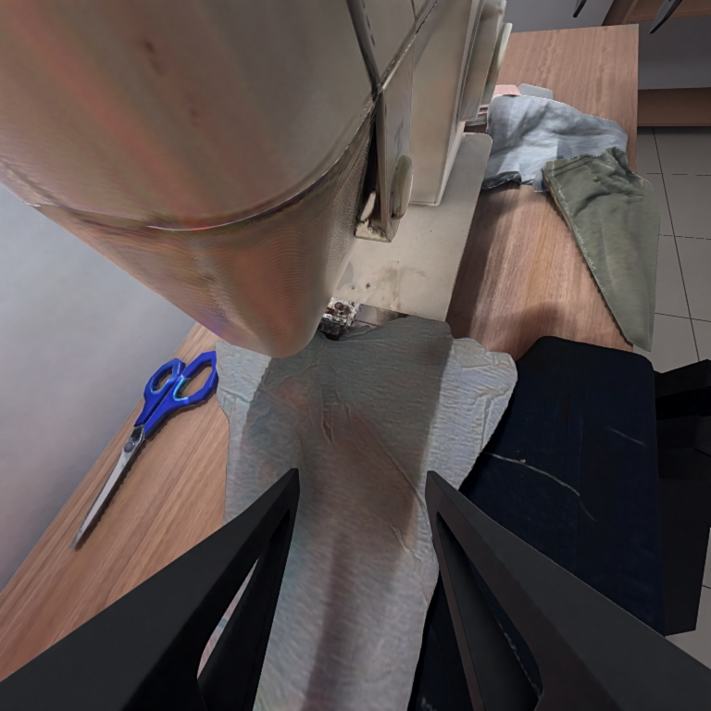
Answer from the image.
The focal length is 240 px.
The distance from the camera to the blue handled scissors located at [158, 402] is 26.2 centimetres.
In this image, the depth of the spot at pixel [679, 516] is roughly 54.1 centimetres.
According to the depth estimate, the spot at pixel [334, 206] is 6.7 centimetres from the camera.
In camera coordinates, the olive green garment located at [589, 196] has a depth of 27.6 centimetres.
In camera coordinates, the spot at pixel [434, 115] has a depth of 18.8 centimetres.
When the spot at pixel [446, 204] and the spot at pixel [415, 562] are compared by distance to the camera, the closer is the spot at pixel [415, 562].
